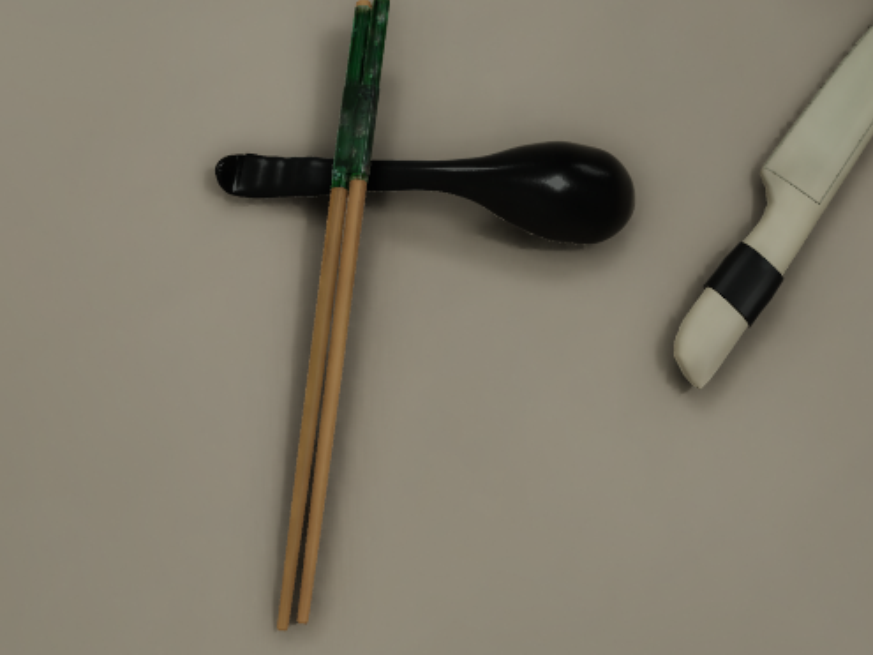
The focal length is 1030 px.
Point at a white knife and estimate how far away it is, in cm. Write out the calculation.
Location: (704, 329)
Edge pixels: (769, 156), (832, 195)
Apparent span = √((832 − 769)² + (195 − 156)²) = 74 px
Physical span ≈ 2.8 cm
Depth = focal length × physical span ÷ apparent span = 1030 × 2.8 ÷ 74 = 39.0 cm
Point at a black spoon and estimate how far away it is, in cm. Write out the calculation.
Location: (591, 184)
Edge pixels: (407, 160), (634, 206)
Apparent span = √((634 − 407)² + (206 − 160)²) = 232 px
Physical span ≈ 8.9 cm
Depth = focal length × physical span ÷ apparent span = 1030 × 8.9 ÷ 232 = 39.5 cm
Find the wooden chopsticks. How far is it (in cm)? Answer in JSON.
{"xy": [364, 67], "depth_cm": 39.6}
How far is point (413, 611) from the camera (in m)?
0.364
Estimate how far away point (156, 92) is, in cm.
41.6
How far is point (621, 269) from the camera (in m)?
0.399
